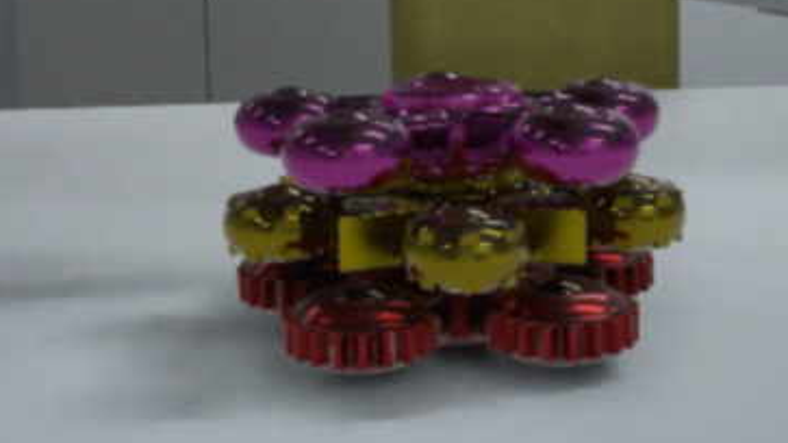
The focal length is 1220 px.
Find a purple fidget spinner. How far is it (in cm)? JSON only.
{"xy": [313, 157], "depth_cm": 17.2}
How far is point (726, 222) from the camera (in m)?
0.281
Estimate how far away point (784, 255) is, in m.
0.251
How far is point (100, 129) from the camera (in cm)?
45.4
